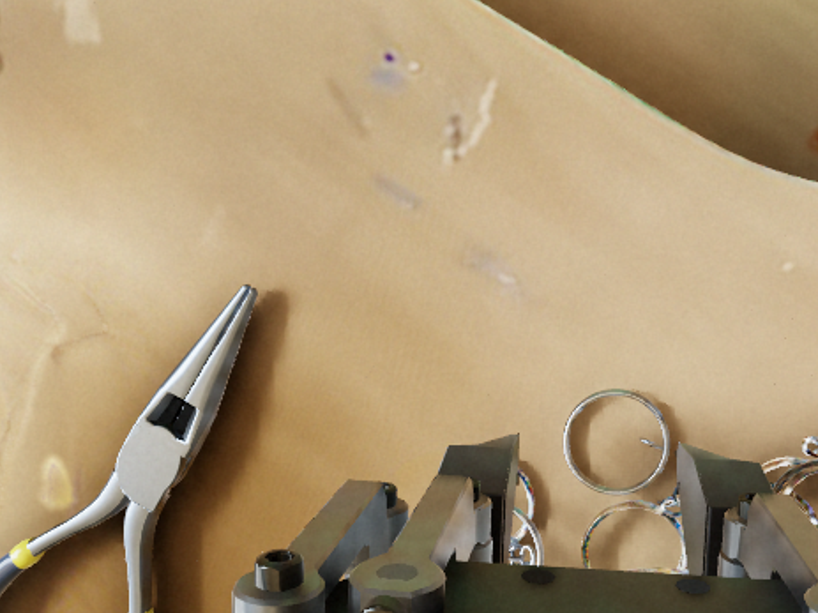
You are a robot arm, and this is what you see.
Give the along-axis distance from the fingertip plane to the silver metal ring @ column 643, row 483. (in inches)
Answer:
0.3
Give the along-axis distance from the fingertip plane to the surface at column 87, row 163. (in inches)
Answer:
0.7
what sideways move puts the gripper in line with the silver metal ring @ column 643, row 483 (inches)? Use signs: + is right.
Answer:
0.5
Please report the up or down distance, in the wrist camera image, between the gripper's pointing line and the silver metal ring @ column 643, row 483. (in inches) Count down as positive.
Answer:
0.4
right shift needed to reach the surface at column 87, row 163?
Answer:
no
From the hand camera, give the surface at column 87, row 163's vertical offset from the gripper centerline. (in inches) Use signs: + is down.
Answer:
-2.5
